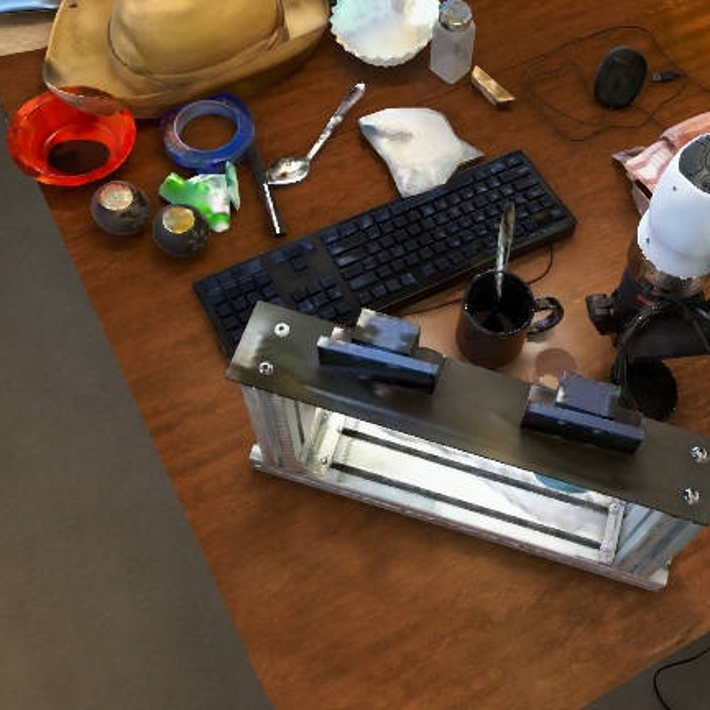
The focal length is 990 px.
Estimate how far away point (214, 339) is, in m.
1.159
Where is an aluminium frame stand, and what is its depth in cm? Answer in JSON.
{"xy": [295, 391], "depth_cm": 86.5}
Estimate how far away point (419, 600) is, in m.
1.061
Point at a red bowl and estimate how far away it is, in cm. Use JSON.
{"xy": [36, 140], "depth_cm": 122.9}
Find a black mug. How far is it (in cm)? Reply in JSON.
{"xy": [475, 342], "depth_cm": 112.7}
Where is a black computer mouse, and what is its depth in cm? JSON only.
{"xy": [615, 89], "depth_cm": 134.7}
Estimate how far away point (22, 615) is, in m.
1.779
